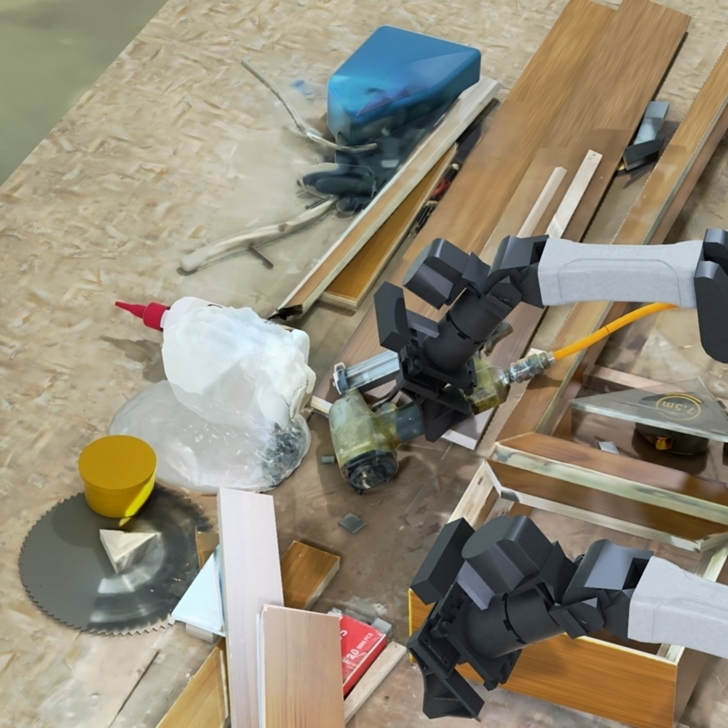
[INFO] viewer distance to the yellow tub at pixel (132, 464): 2.82 meters
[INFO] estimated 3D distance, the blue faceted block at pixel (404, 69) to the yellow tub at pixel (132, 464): 0.85 meters
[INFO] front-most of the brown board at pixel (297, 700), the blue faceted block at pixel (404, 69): The brown board
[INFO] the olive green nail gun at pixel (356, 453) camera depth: 2.85 meters
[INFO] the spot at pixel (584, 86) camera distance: 3.45 meters
